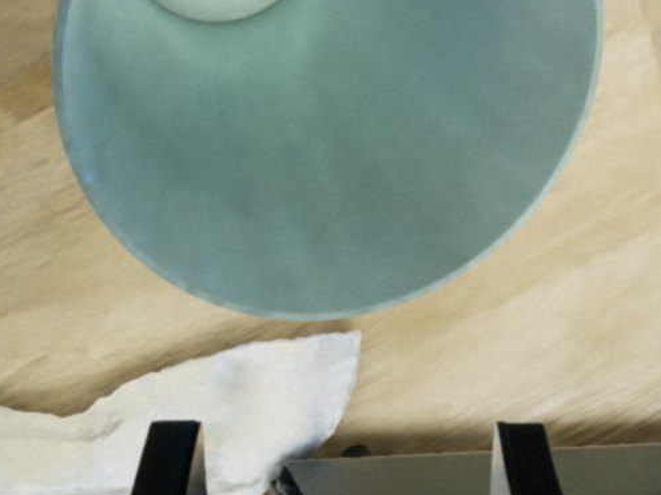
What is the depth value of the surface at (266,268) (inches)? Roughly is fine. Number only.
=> 8
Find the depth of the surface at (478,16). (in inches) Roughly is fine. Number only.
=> 8
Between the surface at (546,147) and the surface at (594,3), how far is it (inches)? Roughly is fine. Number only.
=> 1
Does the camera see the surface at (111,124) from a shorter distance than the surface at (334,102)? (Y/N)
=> Y
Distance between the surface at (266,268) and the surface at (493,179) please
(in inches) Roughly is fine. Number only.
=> 2
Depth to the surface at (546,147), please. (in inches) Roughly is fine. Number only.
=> 7
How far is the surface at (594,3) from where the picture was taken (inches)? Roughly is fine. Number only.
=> 7
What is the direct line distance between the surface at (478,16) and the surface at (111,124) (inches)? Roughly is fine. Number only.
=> 3
